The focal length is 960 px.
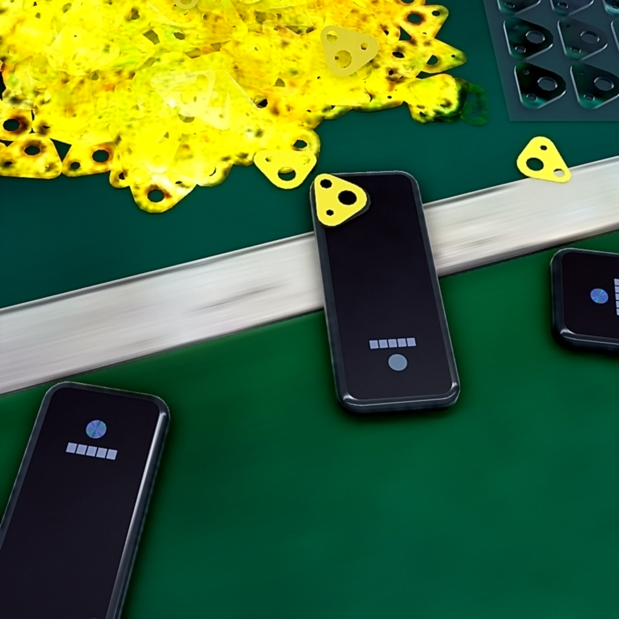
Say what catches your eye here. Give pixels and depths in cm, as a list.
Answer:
- yellow triangular plate [360,58]: 44.9 cm

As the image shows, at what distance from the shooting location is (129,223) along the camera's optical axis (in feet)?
1.33

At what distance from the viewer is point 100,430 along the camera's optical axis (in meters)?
0.35

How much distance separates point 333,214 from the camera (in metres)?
0.40

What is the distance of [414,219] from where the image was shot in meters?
0.41

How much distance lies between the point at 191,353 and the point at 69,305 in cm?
5.3

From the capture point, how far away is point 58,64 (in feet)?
1.44

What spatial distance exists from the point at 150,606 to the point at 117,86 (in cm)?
23.0

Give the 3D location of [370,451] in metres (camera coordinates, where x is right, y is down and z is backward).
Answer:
(0.023, 0.053, -0.359)

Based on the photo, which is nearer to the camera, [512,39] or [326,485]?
[326,485]

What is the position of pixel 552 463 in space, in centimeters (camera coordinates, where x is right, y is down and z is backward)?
(9.1, 5.8, -36.1)

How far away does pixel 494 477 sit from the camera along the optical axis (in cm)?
35.7

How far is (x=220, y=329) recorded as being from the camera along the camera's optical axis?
381mm

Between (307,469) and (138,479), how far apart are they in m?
0.06

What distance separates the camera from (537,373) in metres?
0.38

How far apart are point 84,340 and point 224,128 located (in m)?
0.12

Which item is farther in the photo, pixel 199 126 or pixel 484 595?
pixel 199 126

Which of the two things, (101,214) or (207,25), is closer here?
(101,214)
